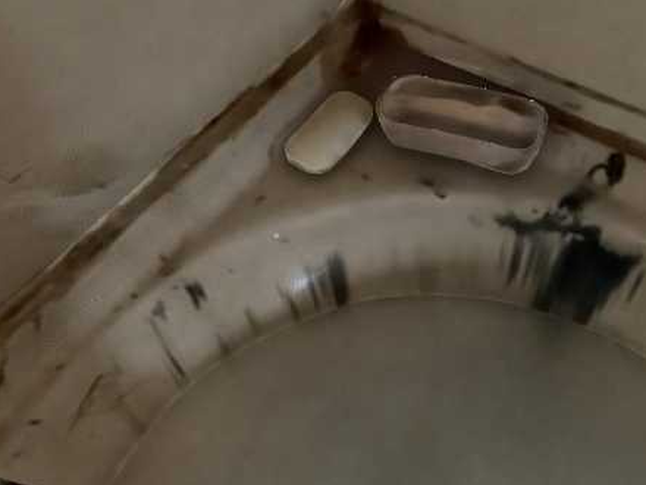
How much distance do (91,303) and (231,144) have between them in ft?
0.405

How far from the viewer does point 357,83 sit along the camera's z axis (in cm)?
49.4

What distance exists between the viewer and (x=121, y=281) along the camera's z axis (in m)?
0.393

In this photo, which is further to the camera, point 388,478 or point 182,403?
point 182,403

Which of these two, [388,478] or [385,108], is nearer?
[388,478]

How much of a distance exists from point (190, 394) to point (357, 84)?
0.763 ft

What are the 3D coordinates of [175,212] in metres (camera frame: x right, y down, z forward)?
(-0.085, -0.017, 0.411)

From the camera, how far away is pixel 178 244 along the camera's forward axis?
414mm

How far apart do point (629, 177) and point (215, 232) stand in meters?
0.245

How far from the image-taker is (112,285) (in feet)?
1.280

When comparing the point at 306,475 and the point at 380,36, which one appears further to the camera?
the point at 380,36

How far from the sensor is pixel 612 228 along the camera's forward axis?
16.71 inches

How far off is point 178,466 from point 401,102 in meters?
0.260

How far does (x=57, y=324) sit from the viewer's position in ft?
1.221

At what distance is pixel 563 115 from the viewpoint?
1.482 feet

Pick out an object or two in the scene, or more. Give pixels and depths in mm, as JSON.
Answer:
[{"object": "translucent soap dish", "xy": [403, 118], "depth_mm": 467}]

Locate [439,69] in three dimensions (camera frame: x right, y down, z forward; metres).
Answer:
(0.077, -0.115, 0.483)

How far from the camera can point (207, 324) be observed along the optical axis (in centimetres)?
43.6
